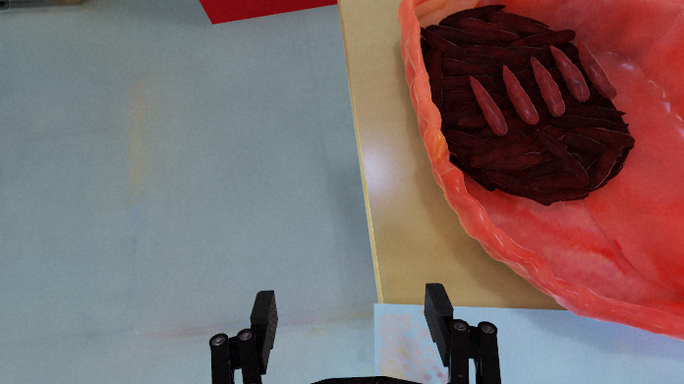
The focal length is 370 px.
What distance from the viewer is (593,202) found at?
0.276m

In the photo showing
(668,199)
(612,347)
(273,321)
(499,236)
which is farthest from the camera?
(668,199)

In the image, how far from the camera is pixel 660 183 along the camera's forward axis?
278mm

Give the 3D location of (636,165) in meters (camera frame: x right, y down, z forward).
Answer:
(0.225, -0.020, 0.282)

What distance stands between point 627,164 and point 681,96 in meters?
0.067

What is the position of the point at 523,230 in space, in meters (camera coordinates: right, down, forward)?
(0.135, 0.028, 0.275)

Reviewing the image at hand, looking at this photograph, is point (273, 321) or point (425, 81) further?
point (425, 81)

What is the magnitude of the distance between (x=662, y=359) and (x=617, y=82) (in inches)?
8.13

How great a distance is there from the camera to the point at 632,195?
0.277 meters

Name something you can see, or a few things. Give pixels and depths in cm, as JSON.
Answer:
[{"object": "red chili", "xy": [492, 119], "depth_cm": 26.3}]

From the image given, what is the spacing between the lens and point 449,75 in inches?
11.52

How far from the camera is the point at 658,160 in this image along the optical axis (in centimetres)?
28.0

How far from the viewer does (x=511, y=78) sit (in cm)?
27.1

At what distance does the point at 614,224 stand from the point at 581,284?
2.05 inches

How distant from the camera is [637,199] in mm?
276

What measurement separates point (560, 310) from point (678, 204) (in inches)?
4.74

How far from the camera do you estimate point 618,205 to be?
27.5 cm
